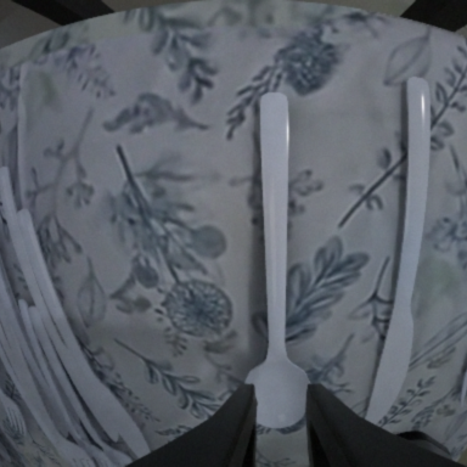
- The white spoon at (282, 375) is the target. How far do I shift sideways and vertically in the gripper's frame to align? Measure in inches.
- 0.1 in right; 0.4 in down.
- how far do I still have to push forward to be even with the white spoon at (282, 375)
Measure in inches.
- About 1.2 in.
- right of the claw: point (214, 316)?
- No.
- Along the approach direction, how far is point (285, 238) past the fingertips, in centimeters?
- About 2.0 cm.
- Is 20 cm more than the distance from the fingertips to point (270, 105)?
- Yes.
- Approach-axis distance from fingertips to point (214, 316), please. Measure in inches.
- About 1.2 in.
